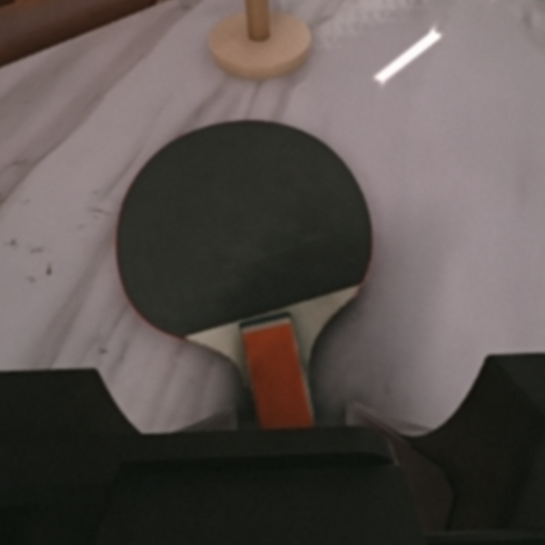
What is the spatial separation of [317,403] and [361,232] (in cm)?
9.2

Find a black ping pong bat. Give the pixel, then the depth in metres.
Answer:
(262, 238), 0.186 metres

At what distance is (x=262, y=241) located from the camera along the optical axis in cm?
18.5

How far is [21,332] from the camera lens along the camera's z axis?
0.599ft

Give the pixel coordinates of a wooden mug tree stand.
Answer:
[256, 52]

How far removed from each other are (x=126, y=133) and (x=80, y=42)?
14.3cm

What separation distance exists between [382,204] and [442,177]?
0.162ft

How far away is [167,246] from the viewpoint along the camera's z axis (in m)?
0.19

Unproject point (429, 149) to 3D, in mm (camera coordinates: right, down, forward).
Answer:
(113, -92, 219)

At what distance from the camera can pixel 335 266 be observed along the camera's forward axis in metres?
0.18

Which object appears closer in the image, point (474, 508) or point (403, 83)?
point (474, 508)

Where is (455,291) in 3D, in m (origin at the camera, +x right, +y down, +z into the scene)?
(0.101, 0.007, 0.178)

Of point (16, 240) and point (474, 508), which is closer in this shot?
point (474, 508)

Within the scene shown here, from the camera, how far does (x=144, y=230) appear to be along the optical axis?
0.19 metres

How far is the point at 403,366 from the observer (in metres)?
0.17

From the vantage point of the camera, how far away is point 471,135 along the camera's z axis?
0.732ft

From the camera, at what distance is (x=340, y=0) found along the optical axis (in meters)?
0.31

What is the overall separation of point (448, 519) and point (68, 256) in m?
0.21

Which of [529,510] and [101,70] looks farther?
[101,70]
